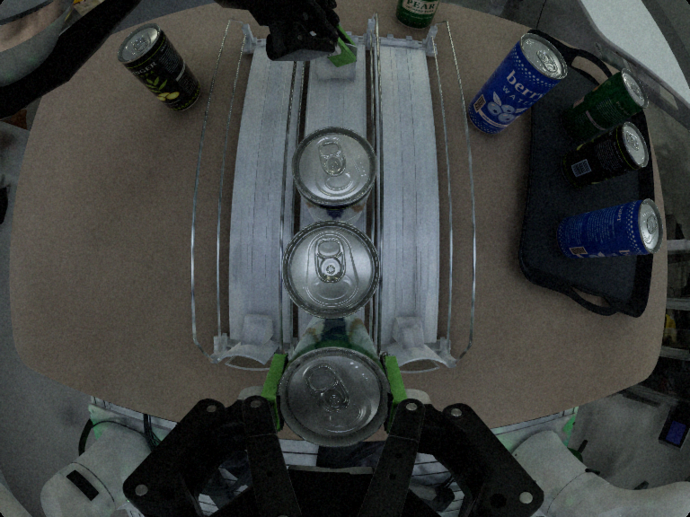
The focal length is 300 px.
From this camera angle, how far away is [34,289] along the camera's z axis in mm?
282

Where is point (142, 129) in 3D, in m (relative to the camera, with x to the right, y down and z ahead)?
(-0.263, -0.167, 0.295)

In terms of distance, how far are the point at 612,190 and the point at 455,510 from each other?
0.652 m

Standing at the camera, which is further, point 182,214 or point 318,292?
point 182,214

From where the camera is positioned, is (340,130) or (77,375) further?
(77,375)

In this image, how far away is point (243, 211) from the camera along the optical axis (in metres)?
0.284

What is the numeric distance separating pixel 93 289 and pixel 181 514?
36.1 centimetres

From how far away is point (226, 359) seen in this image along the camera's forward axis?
0.946ft

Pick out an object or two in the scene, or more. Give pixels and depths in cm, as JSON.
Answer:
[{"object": "black soda can", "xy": [629, 150], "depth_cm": 18.7}, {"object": "blue water can", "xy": [611, 240], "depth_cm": 20.5}, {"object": "green soda can", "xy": [345, 363], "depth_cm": 12.4}]

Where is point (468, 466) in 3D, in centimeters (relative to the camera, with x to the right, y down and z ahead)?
(4.7, 7.9, 8.6)

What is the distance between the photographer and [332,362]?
12.4 centimetres

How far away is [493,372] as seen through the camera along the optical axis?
294 millimetres

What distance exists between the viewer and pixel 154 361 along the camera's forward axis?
0.937 feet

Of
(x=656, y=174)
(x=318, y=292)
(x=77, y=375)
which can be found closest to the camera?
(x=318, y=292)

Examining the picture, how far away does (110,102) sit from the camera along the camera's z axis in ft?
0.967

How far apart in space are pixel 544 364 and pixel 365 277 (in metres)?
0.304

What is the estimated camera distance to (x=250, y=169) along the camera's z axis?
0.285 m

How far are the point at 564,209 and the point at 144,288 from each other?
523mm
